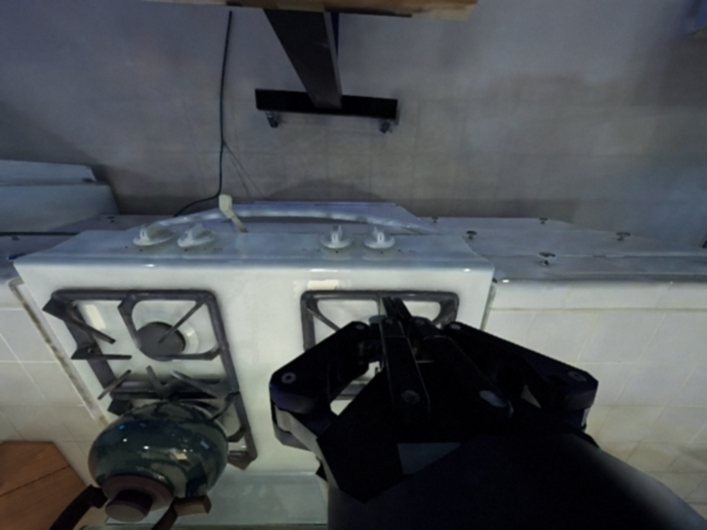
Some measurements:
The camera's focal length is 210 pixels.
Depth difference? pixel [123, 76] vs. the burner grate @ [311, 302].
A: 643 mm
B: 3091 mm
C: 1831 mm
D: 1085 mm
A: 643 mm
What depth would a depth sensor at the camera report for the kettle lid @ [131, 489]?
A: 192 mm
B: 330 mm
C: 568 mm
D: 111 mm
B: 330 mm
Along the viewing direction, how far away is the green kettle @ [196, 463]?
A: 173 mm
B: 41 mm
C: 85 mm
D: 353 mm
D: 353 mm
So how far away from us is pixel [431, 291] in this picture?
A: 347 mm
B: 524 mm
A: 347 mm
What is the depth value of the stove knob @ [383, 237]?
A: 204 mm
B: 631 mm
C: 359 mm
C: 359 mm
